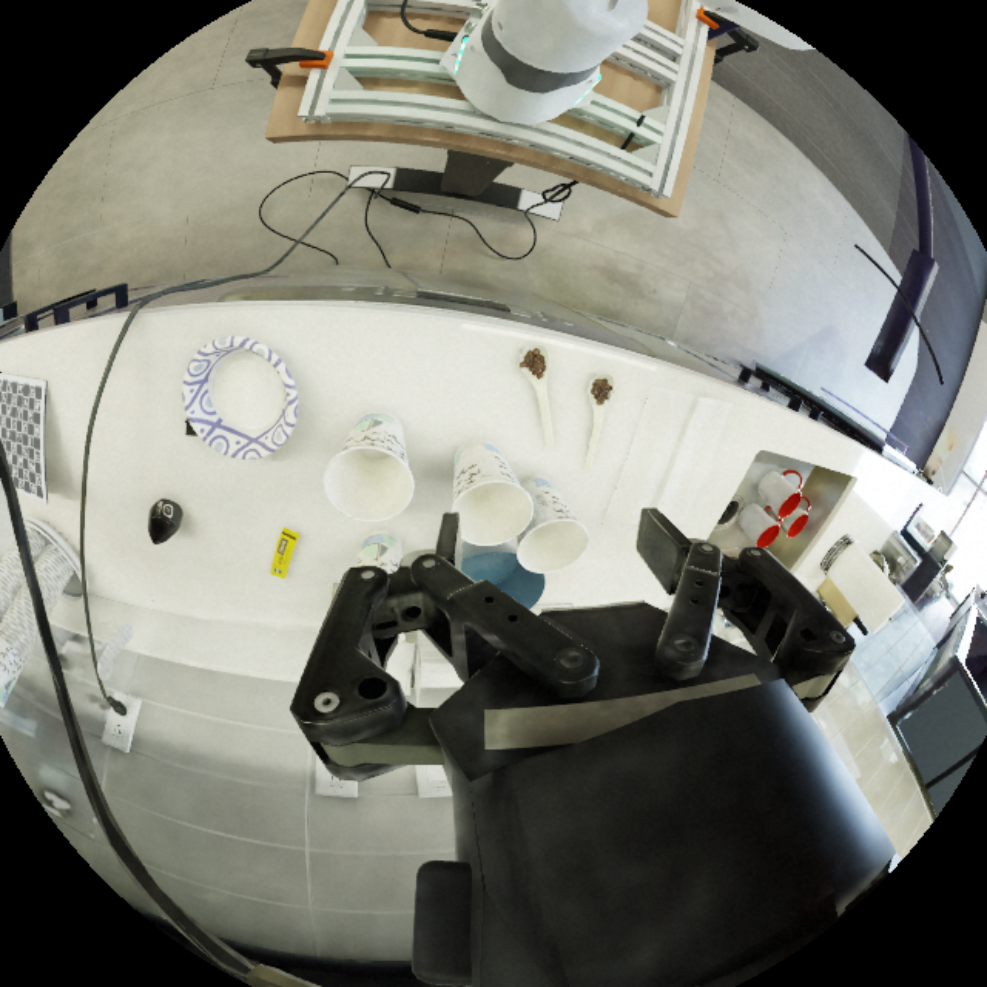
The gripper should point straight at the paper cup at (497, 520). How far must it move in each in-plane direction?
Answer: Left by 0.4 in, down by 4.7 in.
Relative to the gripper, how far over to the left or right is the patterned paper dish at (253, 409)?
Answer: Left by 11.9 in.
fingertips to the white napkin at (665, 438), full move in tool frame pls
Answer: Right by 9.5 in, down by 1.6 in, forward by 13.6 in.
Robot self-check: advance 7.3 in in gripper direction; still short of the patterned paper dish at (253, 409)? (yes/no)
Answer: Yes.
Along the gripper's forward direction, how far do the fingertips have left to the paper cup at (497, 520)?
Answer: 9.8 in.
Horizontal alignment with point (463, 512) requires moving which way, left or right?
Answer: Left.
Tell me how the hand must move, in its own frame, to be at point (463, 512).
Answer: Left by 2.0 in, down by 4.3 in, forward by 9.7 in.
